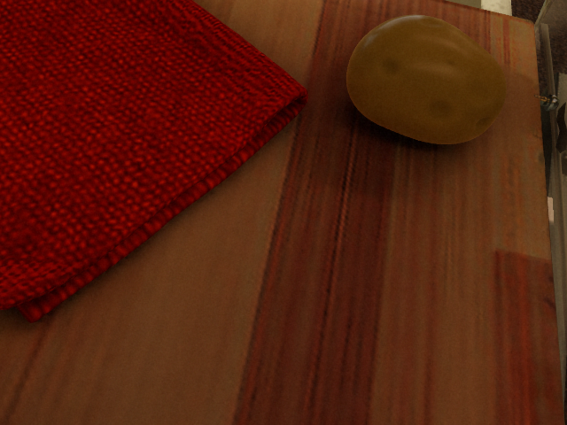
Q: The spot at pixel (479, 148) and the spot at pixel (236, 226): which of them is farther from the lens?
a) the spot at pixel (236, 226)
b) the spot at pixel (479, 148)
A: b)
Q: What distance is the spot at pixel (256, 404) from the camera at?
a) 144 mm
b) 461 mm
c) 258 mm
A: a)
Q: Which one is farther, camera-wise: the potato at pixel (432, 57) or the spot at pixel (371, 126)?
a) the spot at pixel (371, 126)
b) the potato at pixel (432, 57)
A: a)
